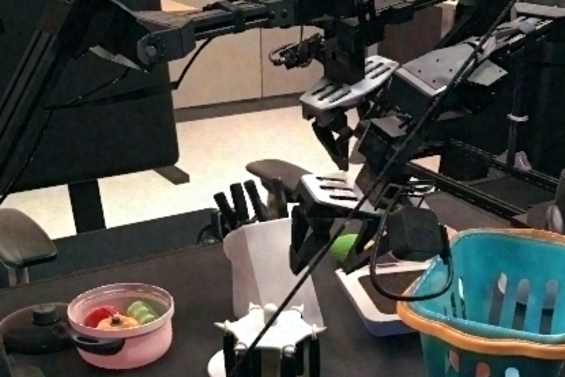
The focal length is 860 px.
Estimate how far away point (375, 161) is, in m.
0.824
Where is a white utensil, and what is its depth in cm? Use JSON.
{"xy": [313, 350], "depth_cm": 64.9}
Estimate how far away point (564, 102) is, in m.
1.503
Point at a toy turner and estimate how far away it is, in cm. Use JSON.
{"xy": [289, 373], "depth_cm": 62.8}
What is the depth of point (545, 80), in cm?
153.7
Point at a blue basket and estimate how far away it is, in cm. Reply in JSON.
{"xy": [475, 252], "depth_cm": 102.4}
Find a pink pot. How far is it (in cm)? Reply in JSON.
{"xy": [105, 343], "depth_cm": 92.3}
